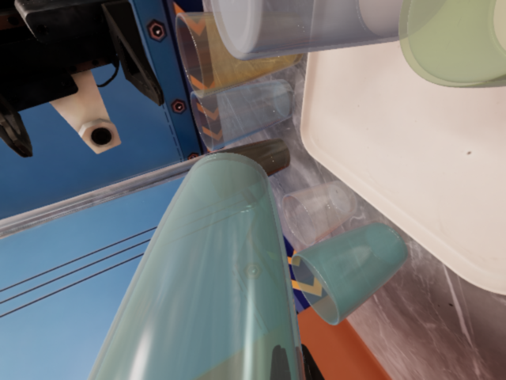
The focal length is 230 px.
> What two moves in the plane normal to the approach direction would put the TCP in line with the clear blue glass at (245,105)?
A. 3 centimetres right, 9 centimetres up
B. 3 centimetres left, 9 centimetres up
C. 3 centimetres right, 9 centimetres down
D. 3 centimetres left, 9 centimetres down
B
> L/R offset to the teal glass at (349,271) from the tips?
A. 8 centimetres right
B. 8 centimetres left
A
> sideways move needed to align with the small colourless glass at (317,217)?
A. 6 centimetres right
B. 6 centimetres left
A
> What forward distance along the approach axis separates the fingertips from the small colourless glass at (317,217)?
A. 17 centimetres
B. 2 centimetres
C. 4 centimetres
D. 9 centimetres
A
> What depth would a depth sensor at the camera report for the teal glass at (349,271)?
A. 23 centimetres
B. 43 centimetres
A
